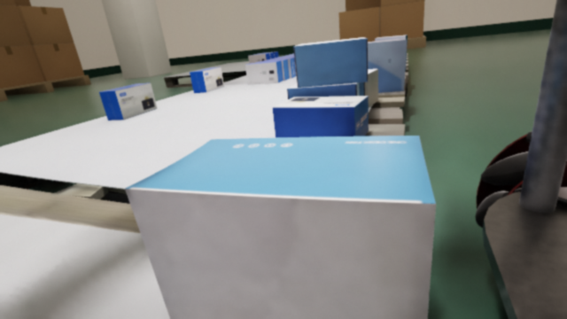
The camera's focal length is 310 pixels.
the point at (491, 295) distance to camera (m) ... 0.347
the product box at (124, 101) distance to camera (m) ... 1.033
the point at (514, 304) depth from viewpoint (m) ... 0.147
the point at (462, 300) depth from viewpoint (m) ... 0.344
